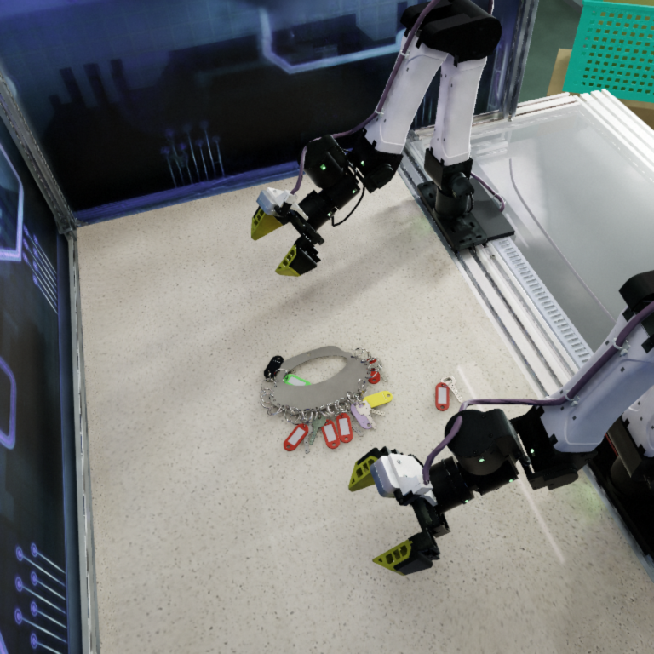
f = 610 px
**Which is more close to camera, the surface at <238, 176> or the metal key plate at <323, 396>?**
The metal key plate at <323, 396>

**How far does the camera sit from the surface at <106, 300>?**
115.8 cm

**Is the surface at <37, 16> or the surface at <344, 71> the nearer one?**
The surface at <37, 16>

